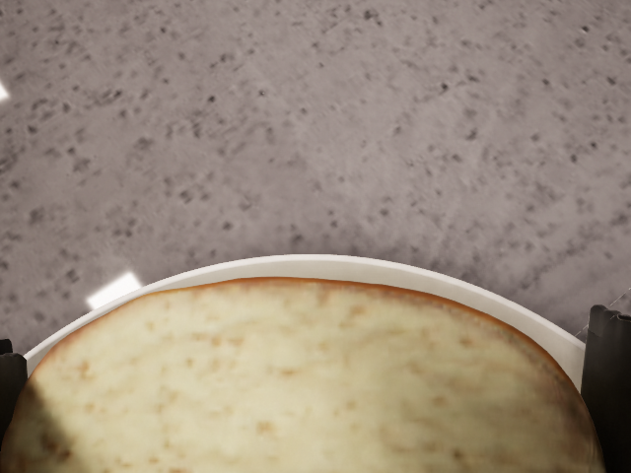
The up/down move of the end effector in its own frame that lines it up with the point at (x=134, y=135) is 1.7 in up.
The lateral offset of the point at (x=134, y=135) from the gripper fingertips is 1.9 in to the left.
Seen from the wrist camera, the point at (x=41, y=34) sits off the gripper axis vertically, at 2.9 in up.
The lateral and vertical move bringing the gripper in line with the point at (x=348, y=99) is 0.5 in to the right and 2.1 in up.
